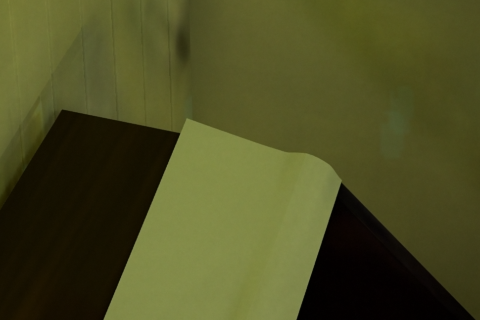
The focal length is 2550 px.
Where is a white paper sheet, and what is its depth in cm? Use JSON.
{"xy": [232, 275], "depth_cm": 233.1}
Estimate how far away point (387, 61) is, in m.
2.921
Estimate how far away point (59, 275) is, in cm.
234.0
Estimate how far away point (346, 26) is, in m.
2.909
